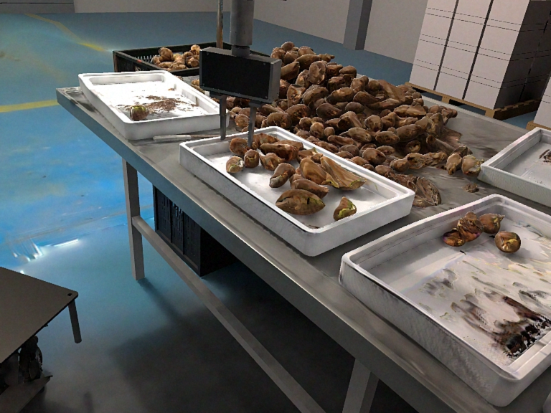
> Compute the depth of the white tray at 107,95 in camera coordinates.
Approximately 1.40 m.
> Please tell me the depth of the spot at 317,144 as seen from the camera.
Approximately 1.18 m.
> depth from camera for the spot at 456,271
Approximately 0.76 m.
> How far does the camera sit from the spot at 235,279?
Approximately 1.93 m.
> What is the depth value of the spot at 511,267?
Approximately 0.79 m.
> I need to know which of the spot at 221,307 and the spot at 72,283 is farther from the camera.
The spot at 72,283.
> what depth is the spot at 197,87 at
Approximately 1.52 m.
